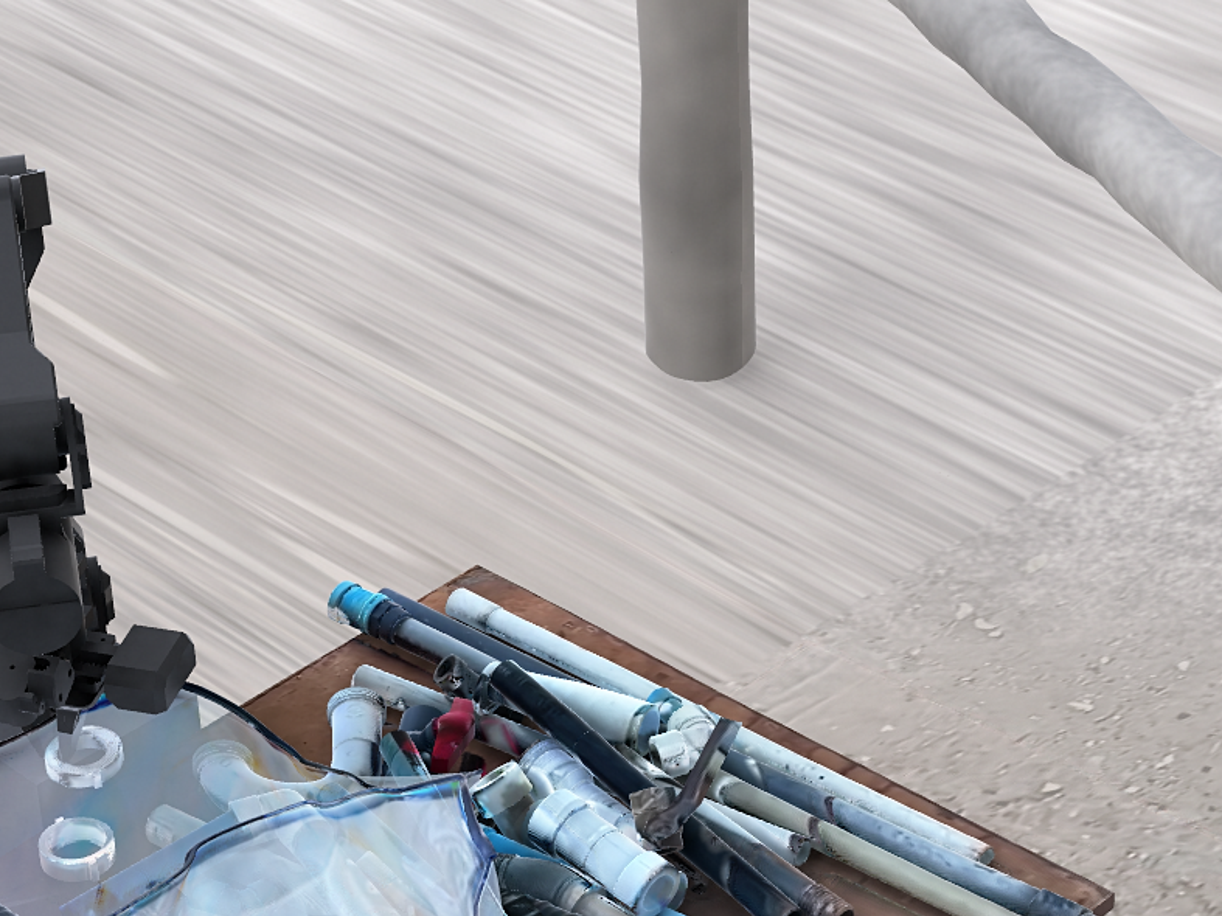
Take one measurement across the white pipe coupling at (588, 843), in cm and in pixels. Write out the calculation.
Real span ≈ 10.6 cm
Edges: (537, 807), (670, 901)
Span in the image = √((670 − 537)² + (901 − 807)²) = 163 px
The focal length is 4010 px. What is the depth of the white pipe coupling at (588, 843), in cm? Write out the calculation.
Depth = focal length × real span / span in the image = 4010 × 10.6 / 163 = 260.8 cm
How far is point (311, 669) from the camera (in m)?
2.801
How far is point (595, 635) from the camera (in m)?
2.825
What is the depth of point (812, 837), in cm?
261.3
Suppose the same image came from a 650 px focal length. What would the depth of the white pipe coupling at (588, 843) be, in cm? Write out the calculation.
Depth = focal length × real span / span in the image = 650 × 10.6 / 163 = 42.3 cm
